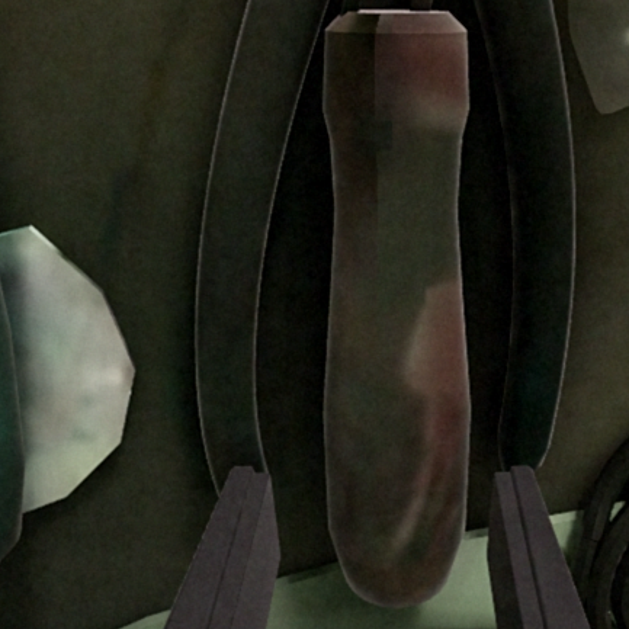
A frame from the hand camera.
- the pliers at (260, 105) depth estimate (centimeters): 11.4
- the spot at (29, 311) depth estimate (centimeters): 13.9
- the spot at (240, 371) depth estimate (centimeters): 13.6
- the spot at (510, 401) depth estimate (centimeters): 15.0
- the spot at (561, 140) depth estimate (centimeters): 12.0
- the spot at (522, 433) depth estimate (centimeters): 15.0
